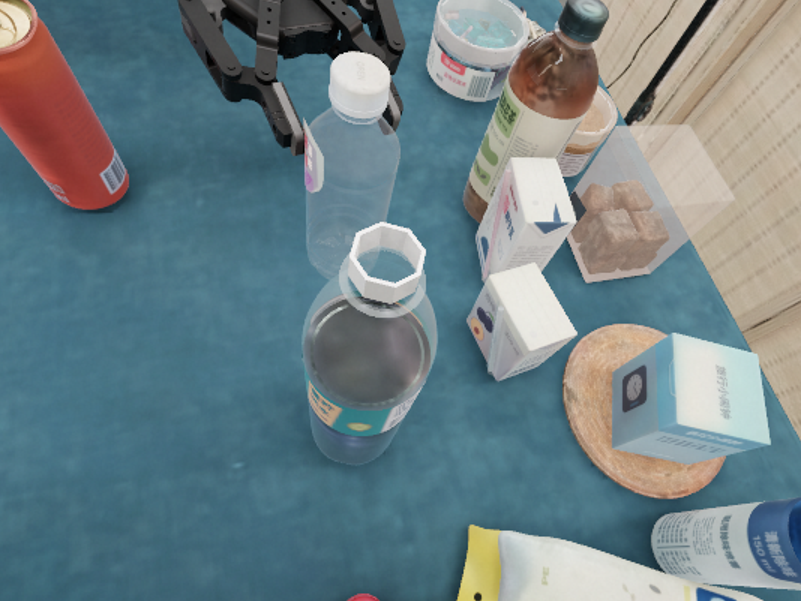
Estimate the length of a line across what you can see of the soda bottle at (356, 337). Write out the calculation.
True size ≈ 5.7 cm
Edges: (307, 313), (428, 373)
Size in the image = sqrt((428 - 307)^2 + (373 - 313)^2) = 135 px
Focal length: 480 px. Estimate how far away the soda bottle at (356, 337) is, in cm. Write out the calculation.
Distance from the camera = focal length * true size / size in the image = 480 * 5.7 / 135 = 20.3 cm
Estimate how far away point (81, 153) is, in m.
0.35
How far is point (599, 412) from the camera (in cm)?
40.7
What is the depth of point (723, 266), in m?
1.04
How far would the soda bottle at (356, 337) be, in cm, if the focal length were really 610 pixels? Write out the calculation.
Distance from the camera = focal length * true size / size in the image = 610 * 5.7 / 135 = 25.8 cm
